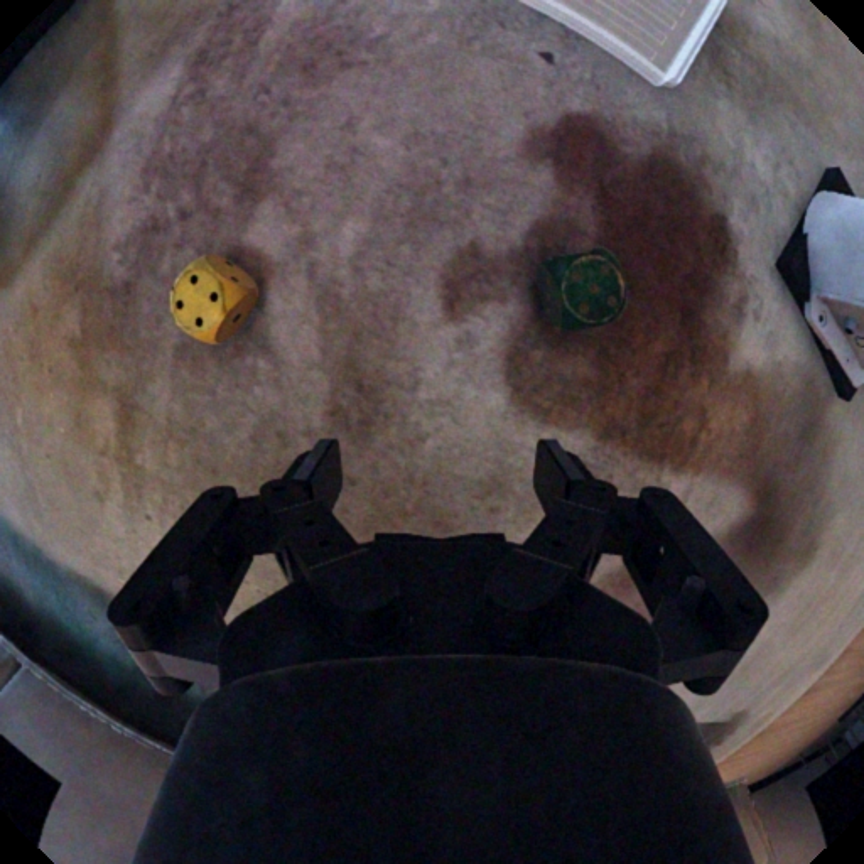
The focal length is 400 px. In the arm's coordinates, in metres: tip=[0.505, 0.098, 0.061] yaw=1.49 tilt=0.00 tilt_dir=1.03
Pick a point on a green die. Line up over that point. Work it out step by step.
Green die: pixel (589, 277)
Going straight down, the gripper lands at: (436, 376)
Gap right in the picture ≈ 0.095 m
Gap up in the picture ≈ 0.078 m
Picture right, in the arm's axes = (cos(yaw), sin(yaw)) = (cos(1.49), sin(1.49)) = (0.081, 0.997)
Picture up, in the arm's axes = (-sin(yaw), cos(yaw)) = (-0.997, 0.081)
Move = gap right · picture right + gap up · picture up = 0.095 · (0.081, 0.997) + 0.078 · (-0.997, 0.081) = (-0.070, 0.101) m
New position = tip + move = (0.505, 0.098) + (-0.070, 0.101) = (0.435, 0.199) m
Length of the move = √((-0.070)² + 0.101²) = 0.123 m
Already lined up (within 0.02 m)? 0.123 ≥ 0.02, so no
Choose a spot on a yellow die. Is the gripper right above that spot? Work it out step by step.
Yellow die: pixel (208, 284)
Going straight down, the gripper lands at: (436, 376)
Gap right in the picture ≈ -0.151 m
Gap up in the picture ≈ 0.079 m
Picture right, in the arm's axes = (cos(yaw), sin(yaw)) = (cos(1.49), sin(1.49)) = (0.081, 0.997)
Picture up, in the arm's axes = (-sin(yaw), cos(yaw)) = (-0.997, 0.081)
Move = gap right · picture right + gap up · picture up = -0.151 · (0.081, 0.997) + 0.079 · (-0.997, 0.081) = (-0.091, -0.144) m
New position = tip + move = (0.505, 0.098) + (-0.091, -0.144) = (0.414, -0.046) m
Length of the move = √((-0.091)² + (-0.144)²) = 0.170 m
Lined up (within 0.02 m)? 0.170 ≥ 0.02, so no
